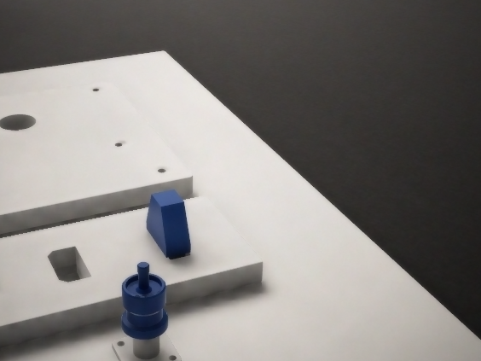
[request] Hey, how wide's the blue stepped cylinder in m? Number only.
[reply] 0.013
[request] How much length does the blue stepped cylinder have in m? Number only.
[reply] 0.024
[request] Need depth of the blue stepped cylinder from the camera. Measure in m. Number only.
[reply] 0.252
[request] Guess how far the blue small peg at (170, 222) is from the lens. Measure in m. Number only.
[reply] 0.295
